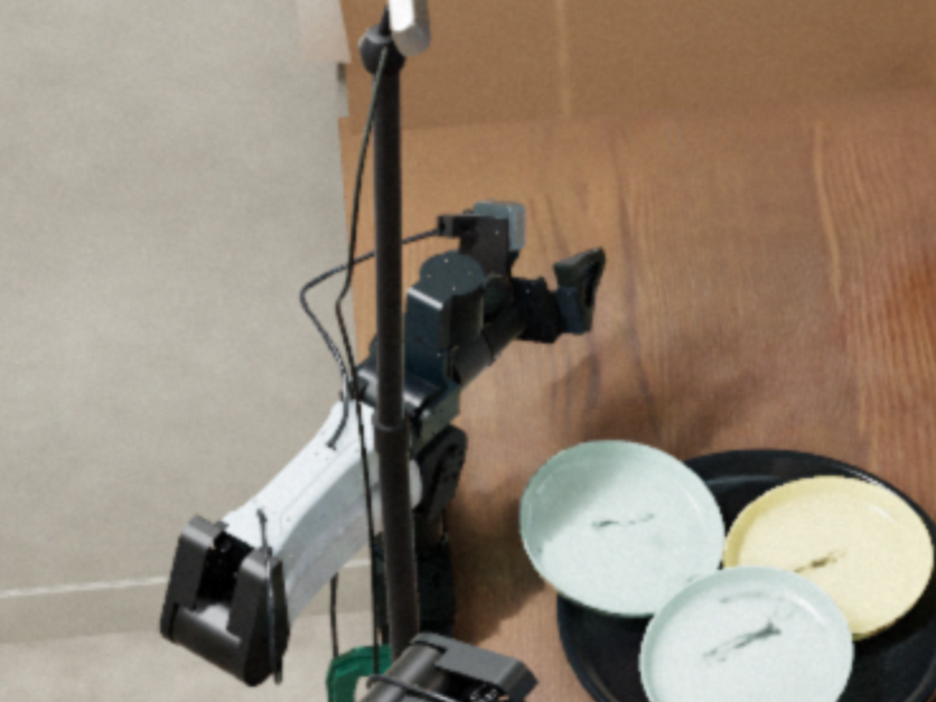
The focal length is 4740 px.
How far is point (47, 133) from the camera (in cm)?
460.4
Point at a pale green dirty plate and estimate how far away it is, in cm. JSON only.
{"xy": [777, 642], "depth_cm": 413.7}
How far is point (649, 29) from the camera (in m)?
4.560
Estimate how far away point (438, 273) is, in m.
4.064
